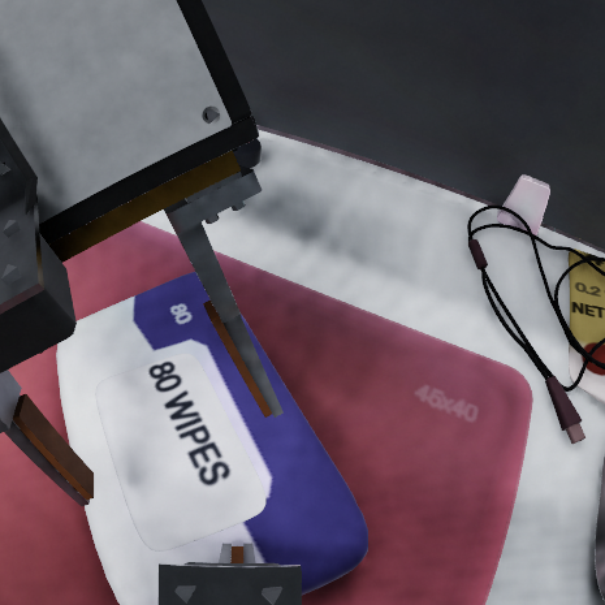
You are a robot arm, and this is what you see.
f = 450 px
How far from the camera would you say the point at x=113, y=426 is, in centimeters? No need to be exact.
Approximately 20 cm.
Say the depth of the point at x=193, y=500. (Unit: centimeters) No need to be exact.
Roughly 18 cm from the viewpoint.
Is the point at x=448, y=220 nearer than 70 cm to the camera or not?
yes
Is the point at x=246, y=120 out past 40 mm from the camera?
yes
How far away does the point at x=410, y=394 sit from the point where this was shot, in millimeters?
It's about 279 mm away.
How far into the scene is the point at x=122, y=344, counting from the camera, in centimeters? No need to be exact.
I'd estimate 24 cm.
